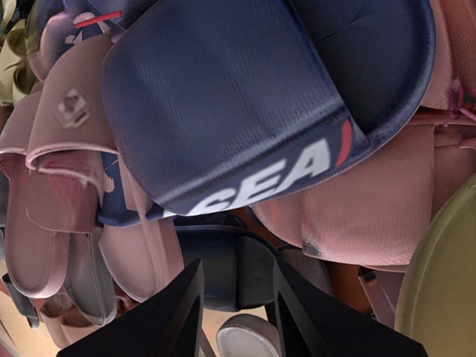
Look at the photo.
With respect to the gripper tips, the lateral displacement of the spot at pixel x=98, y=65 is 9.1 cm to the left.
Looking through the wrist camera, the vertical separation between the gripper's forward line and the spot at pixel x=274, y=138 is 5.5 cm up.
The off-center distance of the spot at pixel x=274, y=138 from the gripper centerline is 1.3 cm to the right.
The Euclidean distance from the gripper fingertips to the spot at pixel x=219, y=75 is 7.9 cm.
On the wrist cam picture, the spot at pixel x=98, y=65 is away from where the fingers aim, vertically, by 8.7 cm up.
